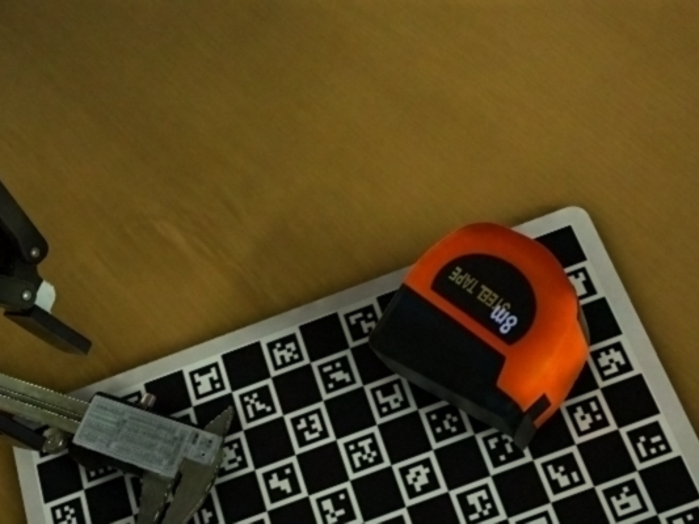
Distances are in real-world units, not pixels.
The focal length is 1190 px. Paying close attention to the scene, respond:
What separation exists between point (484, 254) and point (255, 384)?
128 mm

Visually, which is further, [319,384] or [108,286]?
[108,286]

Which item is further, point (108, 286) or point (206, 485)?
point (108, 286)

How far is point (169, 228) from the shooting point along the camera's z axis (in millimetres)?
620

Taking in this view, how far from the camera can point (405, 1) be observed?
25.85 inches

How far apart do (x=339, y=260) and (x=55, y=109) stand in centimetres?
19.3

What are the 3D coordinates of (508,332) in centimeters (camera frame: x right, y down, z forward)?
(6.7, 3.0, 50.8)

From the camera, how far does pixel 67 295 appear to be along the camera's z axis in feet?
2.013

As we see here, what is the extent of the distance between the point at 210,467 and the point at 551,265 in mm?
176

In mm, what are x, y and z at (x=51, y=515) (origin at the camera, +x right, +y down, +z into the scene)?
(-139, 119, 557)

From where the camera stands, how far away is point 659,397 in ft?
1.745

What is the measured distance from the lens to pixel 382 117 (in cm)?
62.7

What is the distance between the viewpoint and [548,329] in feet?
1.650

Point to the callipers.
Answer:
(142, 444)

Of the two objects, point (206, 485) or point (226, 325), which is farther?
point (226, 325)

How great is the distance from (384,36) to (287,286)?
0.506ft

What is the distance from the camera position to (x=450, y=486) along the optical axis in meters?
0.531

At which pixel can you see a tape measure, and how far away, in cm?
(468,322), 51.6 cm

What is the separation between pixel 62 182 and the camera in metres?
0.644
